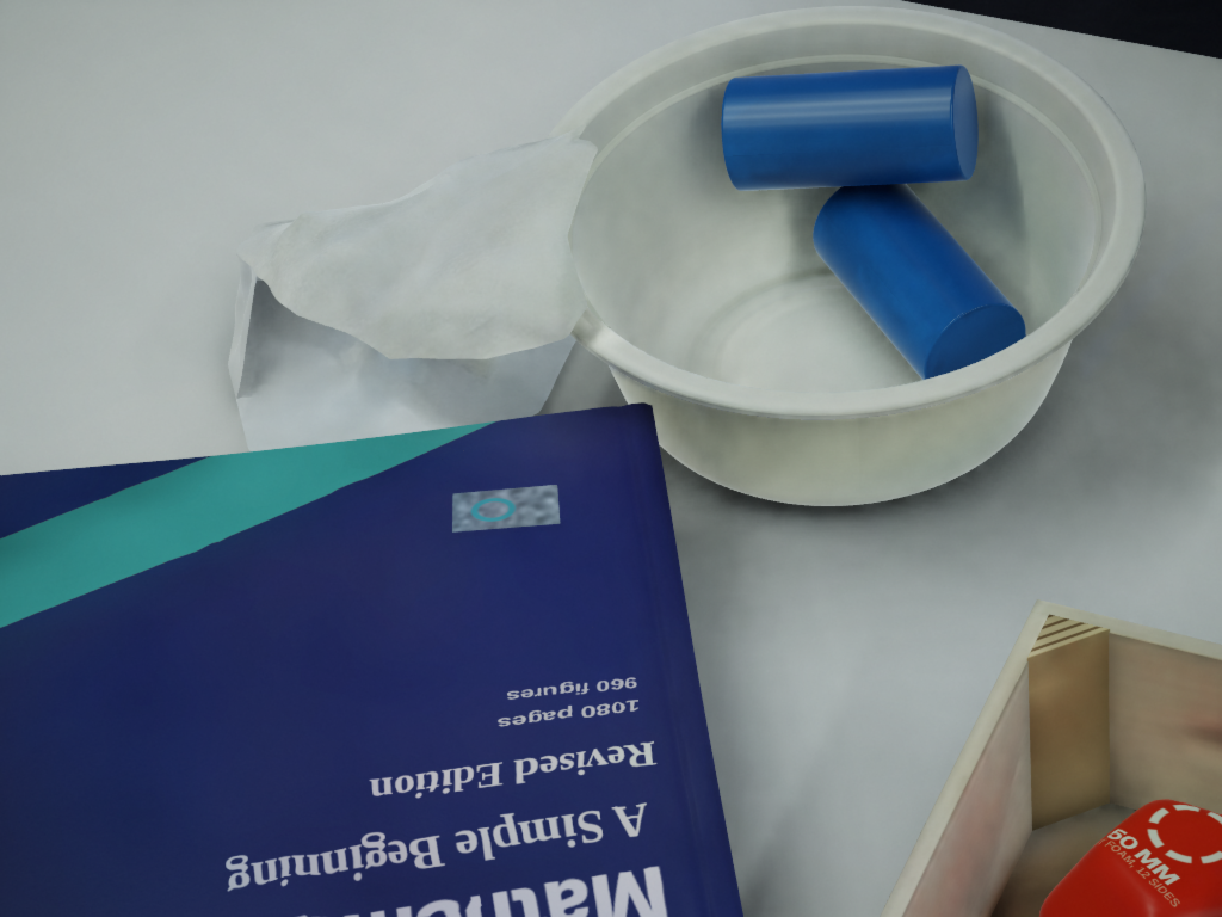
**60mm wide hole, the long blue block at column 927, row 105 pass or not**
yes

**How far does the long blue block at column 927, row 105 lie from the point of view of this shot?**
1039mm

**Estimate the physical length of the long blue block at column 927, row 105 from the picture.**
65mm

